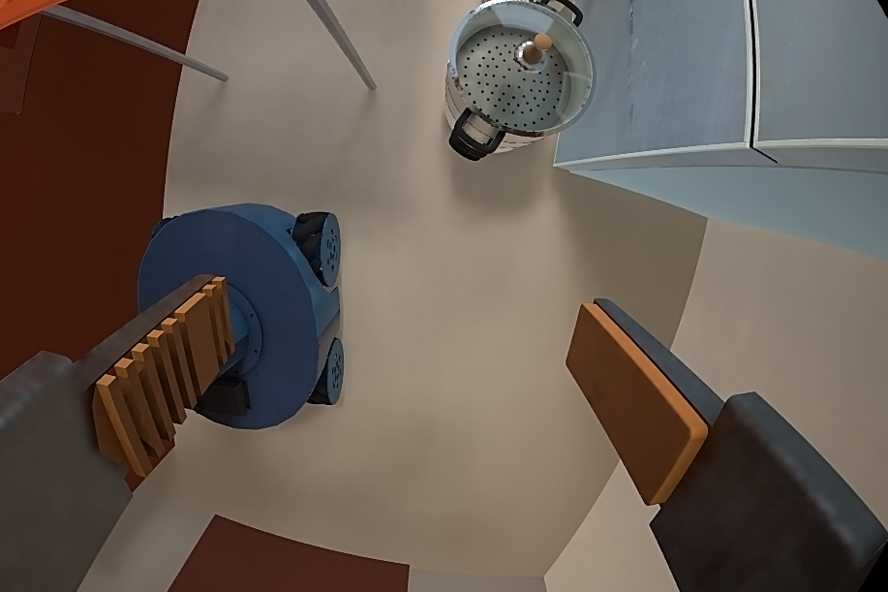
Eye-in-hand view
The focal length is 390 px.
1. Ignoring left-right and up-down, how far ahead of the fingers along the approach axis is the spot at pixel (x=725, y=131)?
Around 26.6cm forward.
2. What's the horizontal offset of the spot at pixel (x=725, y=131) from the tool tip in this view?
34.2cm to the right, roughly.
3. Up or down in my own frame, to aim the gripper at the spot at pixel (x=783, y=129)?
You'd move up.
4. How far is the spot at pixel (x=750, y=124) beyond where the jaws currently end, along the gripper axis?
The spot at pixel (x=750, y=124) is 22.8cm ahead.
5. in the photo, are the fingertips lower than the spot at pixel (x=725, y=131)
Yes.
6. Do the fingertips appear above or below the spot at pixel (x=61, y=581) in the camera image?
In the camera image, the fingertips are above the spot at pixel (x=61, y=581).
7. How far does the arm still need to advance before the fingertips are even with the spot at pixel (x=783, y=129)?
Around 17.6cm to go.
